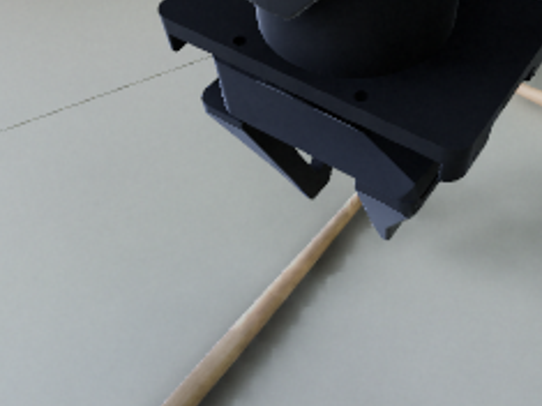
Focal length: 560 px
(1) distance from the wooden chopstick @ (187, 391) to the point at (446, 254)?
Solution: 12.4 cm.
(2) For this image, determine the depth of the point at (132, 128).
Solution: 33.1 cm.
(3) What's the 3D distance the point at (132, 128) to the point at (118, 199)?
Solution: 6.1 cm.
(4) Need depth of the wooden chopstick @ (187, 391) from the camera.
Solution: 19.5 cm.
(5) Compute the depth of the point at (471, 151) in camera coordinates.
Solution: 13.2 cm.
